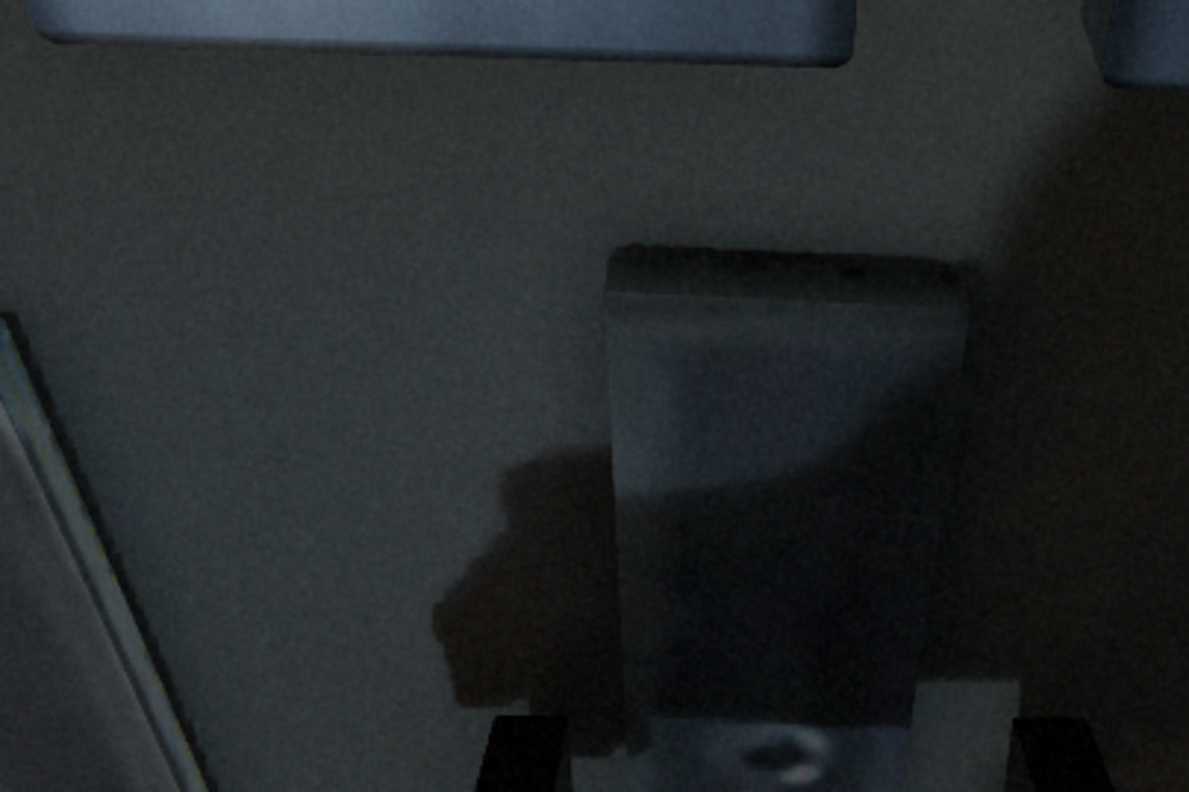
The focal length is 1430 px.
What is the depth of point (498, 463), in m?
0.129
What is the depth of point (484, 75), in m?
0.103
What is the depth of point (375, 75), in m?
0.103
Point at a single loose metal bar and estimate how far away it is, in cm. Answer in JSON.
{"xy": [760, 616], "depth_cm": 13.4}
